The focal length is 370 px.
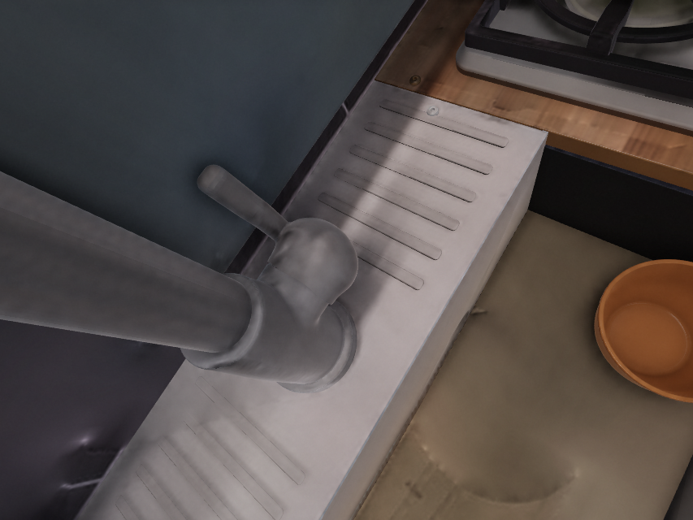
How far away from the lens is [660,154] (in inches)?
6.49

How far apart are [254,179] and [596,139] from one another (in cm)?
16.8

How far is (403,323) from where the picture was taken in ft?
0.596

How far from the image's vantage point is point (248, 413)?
0.194m

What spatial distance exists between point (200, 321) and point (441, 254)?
0.123 meters

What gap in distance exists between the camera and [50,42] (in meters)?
0.075

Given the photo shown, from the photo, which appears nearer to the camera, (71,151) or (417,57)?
(71,151)

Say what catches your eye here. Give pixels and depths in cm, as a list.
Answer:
- tap lever [316, 240]: 14.4 cm
- tap spout [87, 282]: 7.6 cm

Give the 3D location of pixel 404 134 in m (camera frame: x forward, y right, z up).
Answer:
(0.217, 0.035, 0.075)

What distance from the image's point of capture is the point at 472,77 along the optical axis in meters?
0.214

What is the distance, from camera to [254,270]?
22.2 cm

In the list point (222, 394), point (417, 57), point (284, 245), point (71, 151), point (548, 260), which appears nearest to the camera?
point (71, 151)

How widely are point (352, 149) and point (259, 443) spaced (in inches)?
6.76

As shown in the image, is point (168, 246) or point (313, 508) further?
point (313, 508)

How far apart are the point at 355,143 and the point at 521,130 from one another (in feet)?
0.314

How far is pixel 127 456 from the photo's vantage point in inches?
8.30

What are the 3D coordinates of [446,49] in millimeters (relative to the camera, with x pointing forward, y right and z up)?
(228, 63, 133)

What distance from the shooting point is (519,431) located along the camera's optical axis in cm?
23.1
